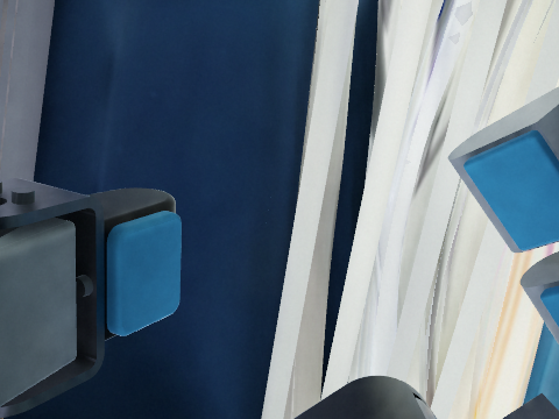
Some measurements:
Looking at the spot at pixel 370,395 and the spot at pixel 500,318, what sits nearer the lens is the spot at pixel 370,395.
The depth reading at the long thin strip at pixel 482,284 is three hundred seventy-three millimetres.
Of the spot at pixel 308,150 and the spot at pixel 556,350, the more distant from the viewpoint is the spot at pixel 556,350.
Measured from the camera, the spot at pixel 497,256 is three hundred sixty-five millimetres away.
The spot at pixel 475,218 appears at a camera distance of three hundred eighty-five millimetres.
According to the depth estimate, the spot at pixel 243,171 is four hundred twelve millimetres from the camera.
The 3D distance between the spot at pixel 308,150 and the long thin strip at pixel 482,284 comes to one hundred three millimetres.
